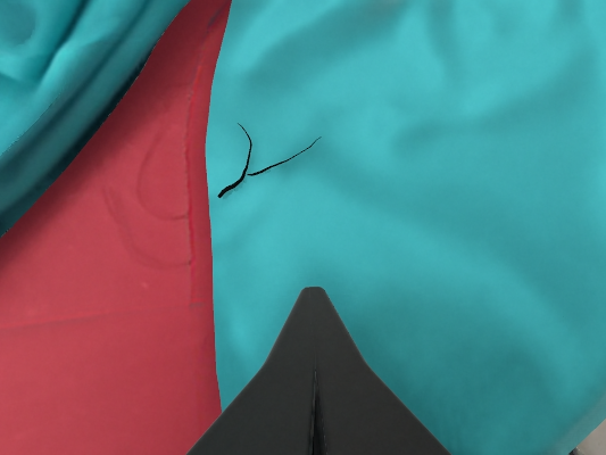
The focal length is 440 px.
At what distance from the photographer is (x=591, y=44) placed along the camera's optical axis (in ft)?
0.462

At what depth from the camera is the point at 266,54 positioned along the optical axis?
14.2 cm

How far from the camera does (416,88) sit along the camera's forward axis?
0.140m

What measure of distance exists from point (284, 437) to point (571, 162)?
123mm

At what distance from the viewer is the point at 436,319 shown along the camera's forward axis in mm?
116

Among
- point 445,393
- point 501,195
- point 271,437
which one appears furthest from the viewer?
point 501,195

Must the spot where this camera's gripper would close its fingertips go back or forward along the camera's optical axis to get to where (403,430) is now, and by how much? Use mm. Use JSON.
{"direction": "back", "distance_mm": 51}

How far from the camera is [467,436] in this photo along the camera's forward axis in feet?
0.329

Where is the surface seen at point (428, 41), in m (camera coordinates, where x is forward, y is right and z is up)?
(0.144, 0.041, 0.061)

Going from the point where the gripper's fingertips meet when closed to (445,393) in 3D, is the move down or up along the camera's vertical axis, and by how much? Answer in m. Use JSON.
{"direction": "down", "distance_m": 0.022}

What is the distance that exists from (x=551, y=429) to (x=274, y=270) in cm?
7.8

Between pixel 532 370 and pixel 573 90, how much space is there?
8.8 cm

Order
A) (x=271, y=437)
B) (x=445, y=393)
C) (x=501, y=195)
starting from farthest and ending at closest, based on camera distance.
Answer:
(x=501, y=195) → (x=445, y=393) → (x=271, y=437)

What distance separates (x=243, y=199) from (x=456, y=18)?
9.4cm

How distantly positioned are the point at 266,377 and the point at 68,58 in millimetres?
118

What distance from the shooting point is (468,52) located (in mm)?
142

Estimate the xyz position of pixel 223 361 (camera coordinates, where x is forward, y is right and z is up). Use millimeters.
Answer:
(114, -21, -35)

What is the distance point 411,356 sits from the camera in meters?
0.113

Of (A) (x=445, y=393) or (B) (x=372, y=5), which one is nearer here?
(A) (x=445, y=393)

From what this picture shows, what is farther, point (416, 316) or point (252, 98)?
point (252, 98)

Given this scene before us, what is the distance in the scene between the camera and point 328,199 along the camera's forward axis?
0.417ft

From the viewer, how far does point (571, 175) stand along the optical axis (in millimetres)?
128

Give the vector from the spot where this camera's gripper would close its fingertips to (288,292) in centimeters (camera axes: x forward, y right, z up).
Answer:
(1.9, -0.6, 0.1)

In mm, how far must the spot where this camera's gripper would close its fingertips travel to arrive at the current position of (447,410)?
41

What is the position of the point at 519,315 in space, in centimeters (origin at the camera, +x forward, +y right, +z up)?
(11.5, 5.7, -2.3)

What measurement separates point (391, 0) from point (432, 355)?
11.4 cm
